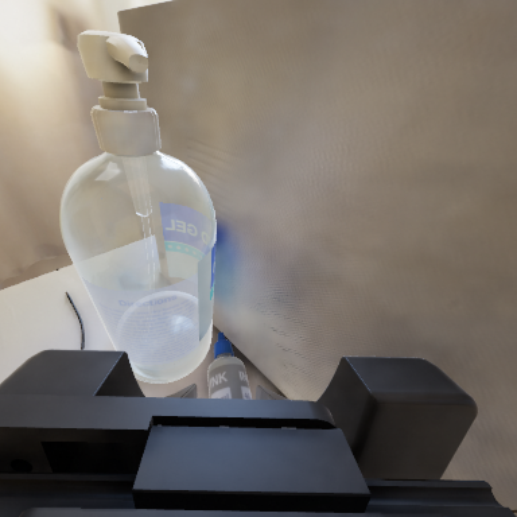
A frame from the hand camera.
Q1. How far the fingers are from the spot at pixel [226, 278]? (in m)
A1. 0.088

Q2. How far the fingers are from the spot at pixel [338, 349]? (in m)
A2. 0.076

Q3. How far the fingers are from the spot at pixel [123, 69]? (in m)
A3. 0.178

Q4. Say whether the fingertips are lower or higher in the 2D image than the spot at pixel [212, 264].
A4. lower

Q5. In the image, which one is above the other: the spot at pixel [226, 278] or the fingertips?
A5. the spot at pixel [226, 278]

